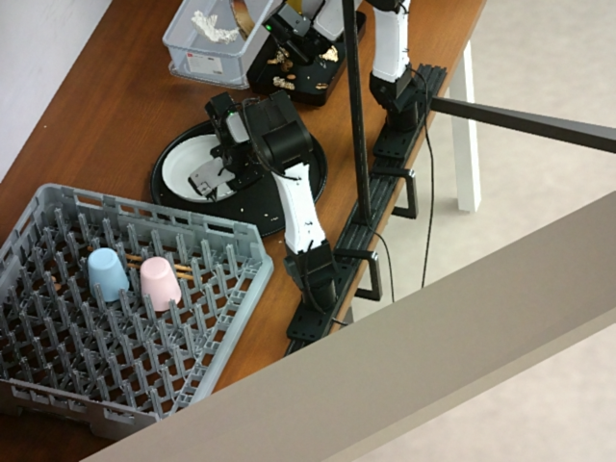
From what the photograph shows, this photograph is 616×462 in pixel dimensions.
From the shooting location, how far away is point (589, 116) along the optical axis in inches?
221.80

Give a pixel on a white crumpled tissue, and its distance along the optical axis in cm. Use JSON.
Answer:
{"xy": [208, 24], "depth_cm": 482.0}

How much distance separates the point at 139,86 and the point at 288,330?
2.712 feet

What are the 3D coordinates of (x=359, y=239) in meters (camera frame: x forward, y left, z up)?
(4.387, -0.101, -0.016)

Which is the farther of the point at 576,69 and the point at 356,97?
the point at 576,69

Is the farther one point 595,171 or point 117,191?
point 595,171

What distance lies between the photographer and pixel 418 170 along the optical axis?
556.7 centimetres

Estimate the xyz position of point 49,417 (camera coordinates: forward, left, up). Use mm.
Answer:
(4185, 483, -348)

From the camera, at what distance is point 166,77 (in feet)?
15.735

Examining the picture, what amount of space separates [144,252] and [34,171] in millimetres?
438

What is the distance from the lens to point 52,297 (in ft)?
14.296

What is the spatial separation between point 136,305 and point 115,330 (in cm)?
9.5

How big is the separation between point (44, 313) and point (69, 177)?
1.314 feet

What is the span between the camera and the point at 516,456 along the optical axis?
493.1 centimetres

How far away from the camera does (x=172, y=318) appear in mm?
4257

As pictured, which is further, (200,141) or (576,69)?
(576,69)

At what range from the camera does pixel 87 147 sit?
15.331 feet

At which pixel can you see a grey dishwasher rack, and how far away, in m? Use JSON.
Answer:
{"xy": [107, 218], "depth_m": 4.471}

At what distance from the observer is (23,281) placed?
434.9cm
